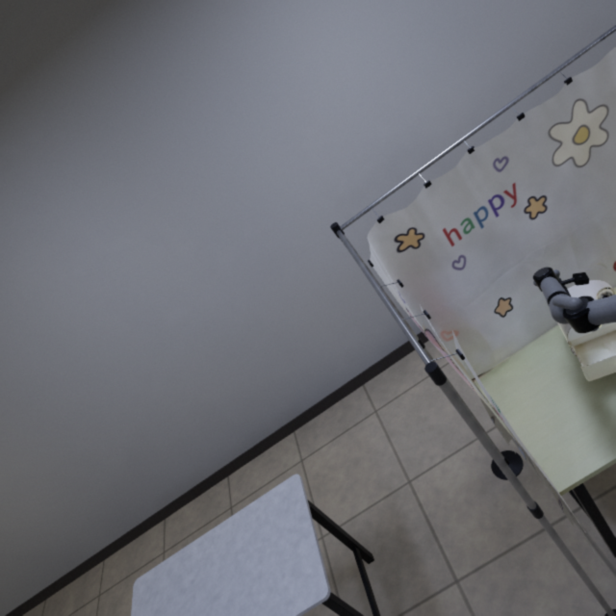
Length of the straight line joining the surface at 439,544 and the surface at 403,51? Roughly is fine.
2.5m

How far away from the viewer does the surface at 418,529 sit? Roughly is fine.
2.7m

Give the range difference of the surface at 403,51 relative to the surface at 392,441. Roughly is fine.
-0.5m

